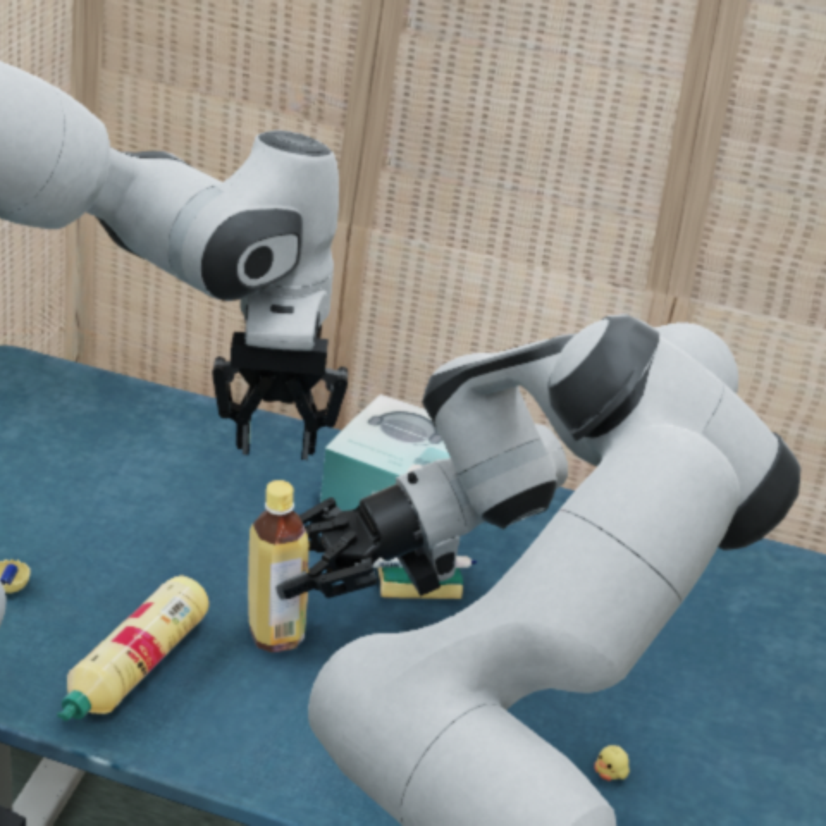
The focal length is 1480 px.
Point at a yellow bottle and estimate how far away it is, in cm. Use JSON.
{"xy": [100, 673], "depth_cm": 153.0}
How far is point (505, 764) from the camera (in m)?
1.00
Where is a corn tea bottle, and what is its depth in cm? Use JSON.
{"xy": [267, 549], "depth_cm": 157.5}
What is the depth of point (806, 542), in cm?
218.7
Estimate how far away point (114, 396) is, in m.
2.08
